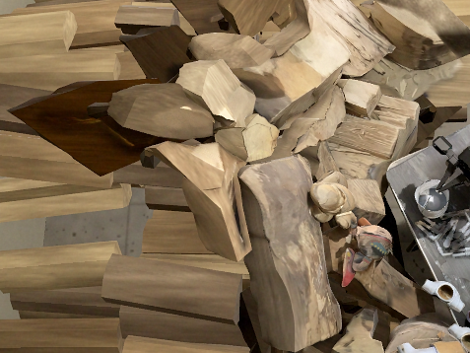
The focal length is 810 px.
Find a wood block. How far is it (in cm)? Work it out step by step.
Location: (153, 113)
Endpoints: (161, 84), (161, 137)
Apparent size = 137 − 84 = 53 px
True size ≈ 13.9 cm
Distance from the camera = focal length × true size / apparent size = 810 × 13.9 / 53 = 212.4 cm
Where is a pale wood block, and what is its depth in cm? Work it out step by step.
Location: (208, 79)
Endpoints: (194, 62), (246, 126)
Apparent size = √((246 − 194)² + (126 − 62)²) = 82 px
True size ≈ 22.0 cm
Distance from the camera = focal length × true size / apparent size = 810 × 22.0 / 82 = 217.3 cm
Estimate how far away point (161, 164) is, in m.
2.24
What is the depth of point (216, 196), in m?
1.99
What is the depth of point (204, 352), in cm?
230.6
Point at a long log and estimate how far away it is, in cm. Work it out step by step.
Location: (300, 308)
Endpoints: (266, 161), (305, 347)
Apparent size = √((305 − 266)² + (347 − 161)²) = 190 px
True size ≈ 46.3 cm
Distance from the camera = focal length × true size / apparent size = 810 × 46.3 / 190 = 197.4 cm
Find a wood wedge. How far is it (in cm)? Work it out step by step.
Location: (204, 179)
Endpoints: (189, 144), (252, 248)
Apparent size = √((252 − 189)² + (248 − 144)²) = 122 px
True size ≈ 30.4 cm
Distance from the camera = focal length × true size / apparent size = 810 × 30.4 / 122 = 201.8 cm
